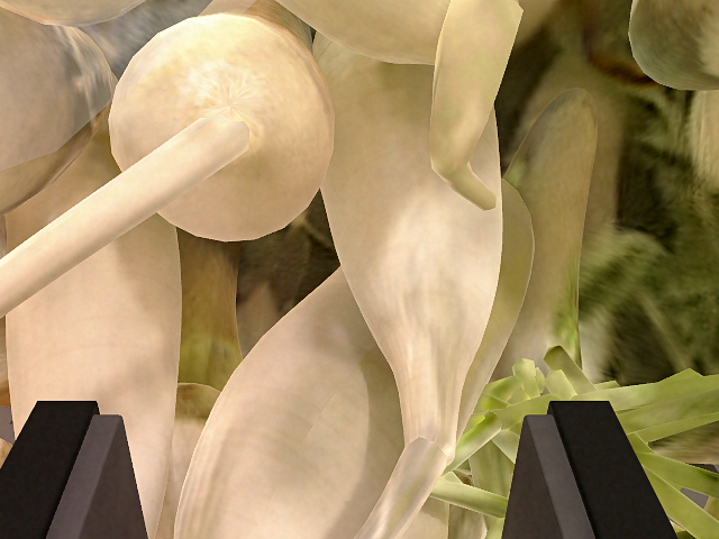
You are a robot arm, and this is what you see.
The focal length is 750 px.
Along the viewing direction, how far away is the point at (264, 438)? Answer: 156 mm.
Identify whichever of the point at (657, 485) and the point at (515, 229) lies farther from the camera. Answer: The point at (515, 229).
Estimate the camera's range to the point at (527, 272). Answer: About 231 mm.
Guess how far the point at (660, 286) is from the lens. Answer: 254 mm, roughly.
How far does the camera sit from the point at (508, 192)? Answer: Around 241 mm.
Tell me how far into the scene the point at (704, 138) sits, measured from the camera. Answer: About 255 mm from the camera.
